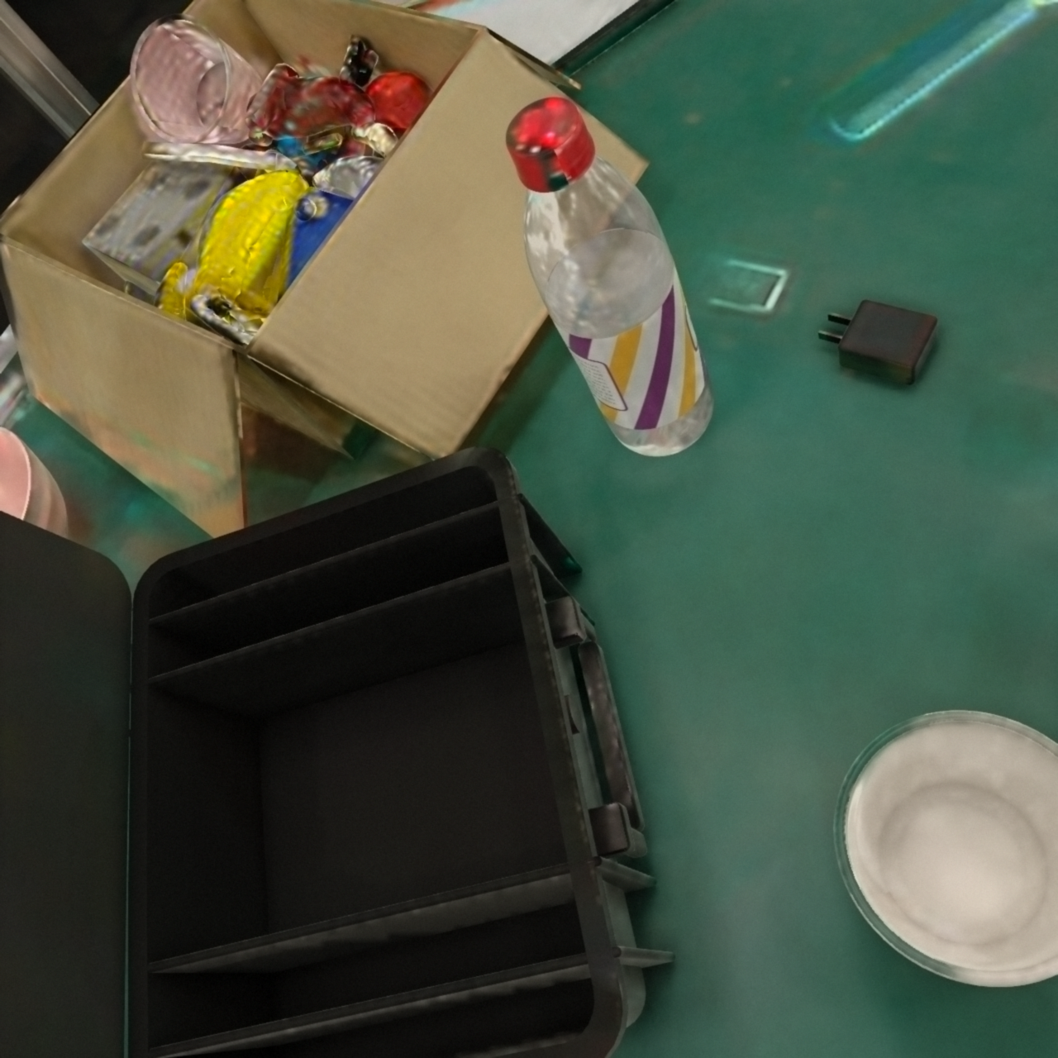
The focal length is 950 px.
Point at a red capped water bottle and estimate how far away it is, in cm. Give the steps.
Location: (612, 331)
Edge pixels: (561, 335), (680, 284)
Apparent size = sqrt((680 - 561)**2 + (335 - 284)**2) = 129 px
True size ~ 6.0 cm
Distance = focal length * true size / apparent size = 950 * 6.0 / 129 = 44.2 cm
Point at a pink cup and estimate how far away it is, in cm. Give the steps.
Location: (172, 101)
Edge pixels: (130, 65), (251, 97)
Apparent size = sqrt((251 - 130)**2 + (97 - 65)**2) = 125 px
True size ~ 8.1 cm
Distance = focal length * true size / apparent size = 950 * 8.1 / 125 = 61.6 cm
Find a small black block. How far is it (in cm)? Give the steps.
Location: (904, 351)
Edge pixels: (866, 373), (886, 304)
Apparent size = sqrt((886 - 866)**2 + (373 - 304)**2) = 72 px
True size ~ 3.8 cm
Distance = focal length * true size / apparent size = 950 * 3.8 / 72 = 50.1 cm
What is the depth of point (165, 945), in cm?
42.9
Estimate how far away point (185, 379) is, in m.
0.562
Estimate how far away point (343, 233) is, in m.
0.535
